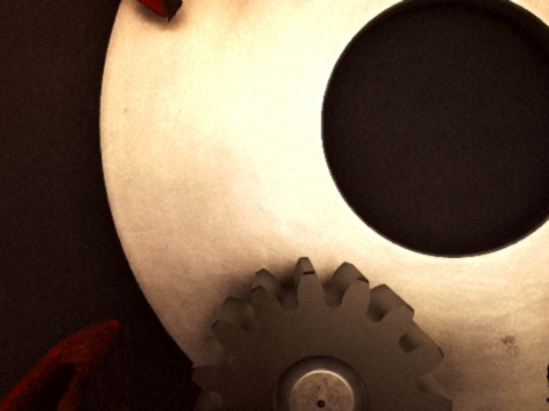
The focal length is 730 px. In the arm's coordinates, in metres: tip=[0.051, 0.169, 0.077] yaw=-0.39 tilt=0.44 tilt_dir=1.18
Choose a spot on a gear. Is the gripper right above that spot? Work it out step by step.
Gear: pixel (261, 339)
Where the gripper would land: (322, 351)
Error right in the picture ≈ -0.010 m
Error up in the picture ≈ 0.001 m
Picture right, in the arm's axes = (cos(yaw), sin(yaw)) = (cos(-0.39), sin(-0.39)) = (0.925, -0.380)
Picture up, in the arm's axes = (-sin(yaw), cos(yaw)) = (0.380, 0.925)
Move = error right × picture right + error up × picture up = -0.010 × (0.925, -0.380) + 0.001 × (0.380, 0.925) = (-0.009, 0.005) m
Target = tip + move = (0.051, 0.169) + (-0.009, 0.005) = (0.042, 0.174) m
Distance to move = √((-0.009)² + 0.005²) = 0.010 m
Lined up (within 0.02 m)? 0.010 < 0.02, so yes
